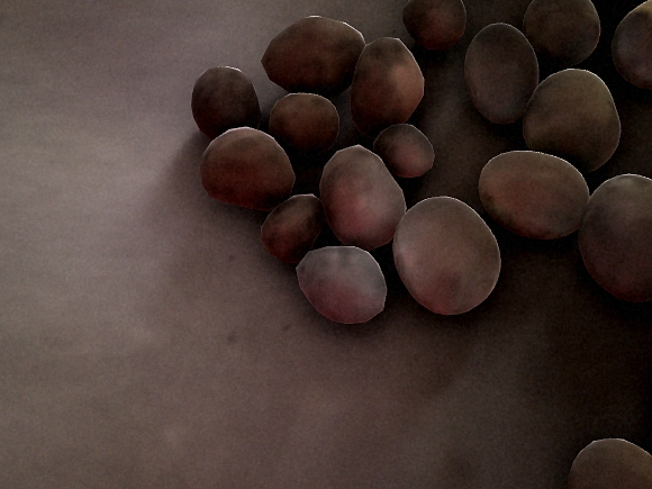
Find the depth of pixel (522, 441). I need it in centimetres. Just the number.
32.2
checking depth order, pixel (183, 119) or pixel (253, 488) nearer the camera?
pixel (253, 488)
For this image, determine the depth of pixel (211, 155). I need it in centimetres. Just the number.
37.1
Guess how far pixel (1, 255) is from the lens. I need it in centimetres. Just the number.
40.7
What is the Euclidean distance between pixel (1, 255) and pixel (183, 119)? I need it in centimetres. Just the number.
10.9
